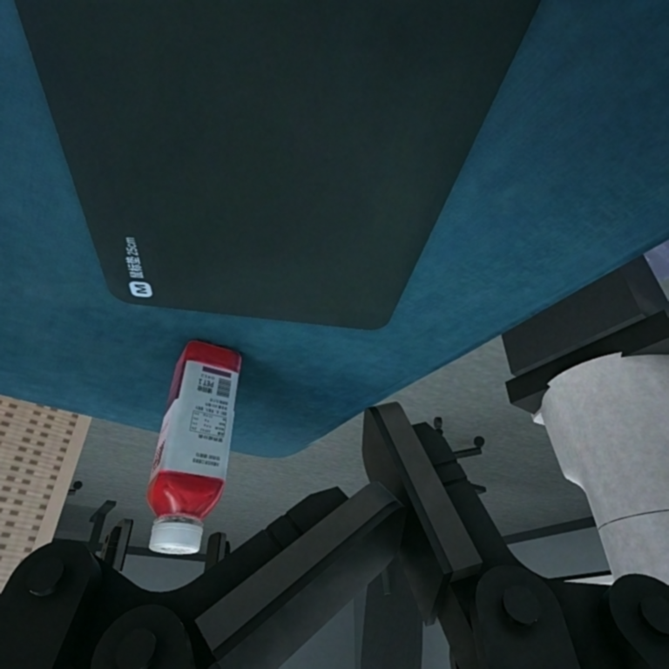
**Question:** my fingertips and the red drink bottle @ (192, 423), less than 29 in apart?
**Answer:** Yes

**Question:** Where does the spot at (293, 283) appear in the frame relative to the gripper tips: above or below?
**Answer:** Above

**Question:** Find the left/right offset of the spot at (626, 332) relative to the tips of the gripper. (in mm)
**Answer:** right: 267

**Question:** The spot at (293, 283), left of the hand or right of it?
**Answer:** left

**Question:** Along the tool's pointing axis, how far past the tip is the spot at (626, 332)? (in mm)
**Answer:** 277

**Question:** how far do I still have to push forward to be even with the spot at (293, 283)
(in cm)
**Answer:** 26.0

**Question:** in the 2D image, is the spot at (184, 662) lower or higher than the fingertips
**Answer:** Lower

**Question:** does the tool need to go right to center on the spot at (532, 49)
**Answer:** Yes

